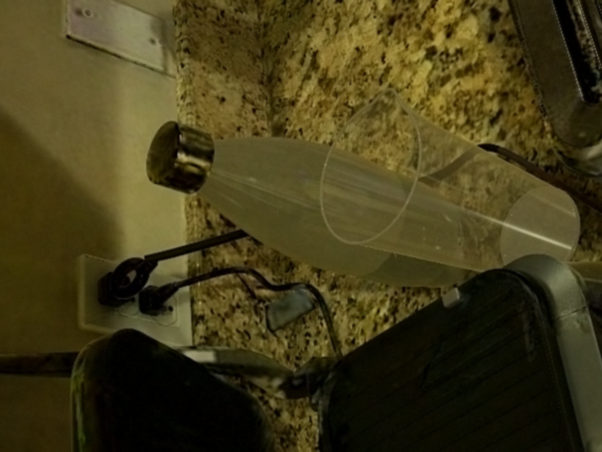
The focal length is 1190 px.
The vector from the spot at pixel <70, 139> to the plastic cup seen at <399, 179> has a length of 349 mm.
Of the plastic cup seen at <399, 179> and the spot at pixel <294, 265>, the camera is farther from the spot at pixel <294, 265>.
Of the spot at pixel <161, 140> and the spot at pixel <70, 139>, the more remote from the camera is the spot at pixel <70, 139>.
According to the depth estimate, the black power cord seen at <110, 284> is 991 mm from the camera.
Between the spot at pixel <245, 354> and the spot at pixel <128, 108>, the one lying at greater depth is the spot at pixel <128, 108>.
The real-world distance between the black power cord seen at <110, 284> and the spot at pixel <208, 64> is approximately 303 mm.
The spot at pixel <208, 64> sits 1198 mm from the camera.
